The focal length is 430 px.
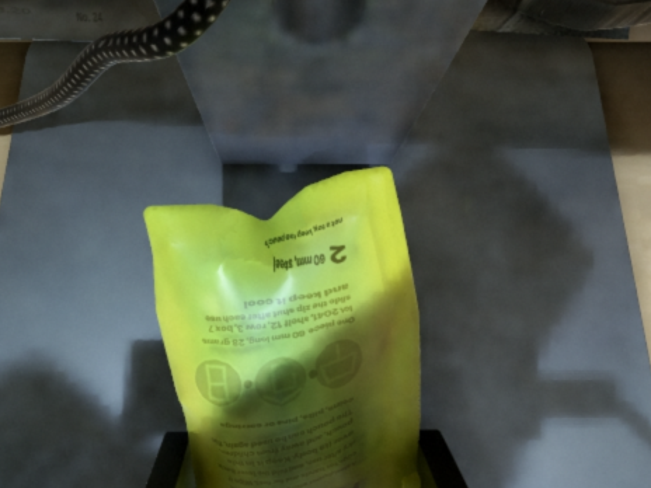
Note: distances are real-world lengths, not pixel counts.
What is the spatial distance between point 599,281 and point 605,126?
0.213ft

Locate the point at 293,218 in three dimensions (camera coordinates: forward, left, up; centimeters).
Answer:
(9.4, 0.8, 0.6)

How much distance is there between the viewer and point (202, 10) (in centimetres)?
5.7

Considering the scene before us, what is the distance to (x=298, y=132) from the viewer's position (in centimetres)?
14.5

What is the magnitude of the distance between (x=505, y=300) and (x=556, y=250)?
2.9cm

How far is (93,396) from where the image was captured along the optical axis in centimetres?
14.8

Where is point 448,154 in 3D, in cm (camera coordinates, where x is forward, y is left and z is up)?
(17.8, -4.9, 3.7)

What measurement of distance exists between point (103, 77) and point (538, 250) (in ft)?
0.632

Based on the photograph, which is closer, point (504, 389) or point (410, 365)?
point (410, 365)

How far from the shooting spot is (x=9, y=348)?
0.486 ft

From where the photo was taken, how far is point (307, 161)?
17.0cm

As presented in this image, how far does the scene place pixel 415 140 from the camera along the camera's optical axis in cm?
17.9

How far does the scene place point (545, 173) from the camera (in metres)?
0.180

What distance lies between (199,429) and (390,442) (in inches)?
1.90

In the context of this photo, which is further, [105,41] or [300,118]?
[300,118]

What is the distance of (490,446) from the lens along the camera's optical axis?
0.157 meters

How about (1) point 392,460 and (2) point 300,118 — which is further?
(2) point 300,118
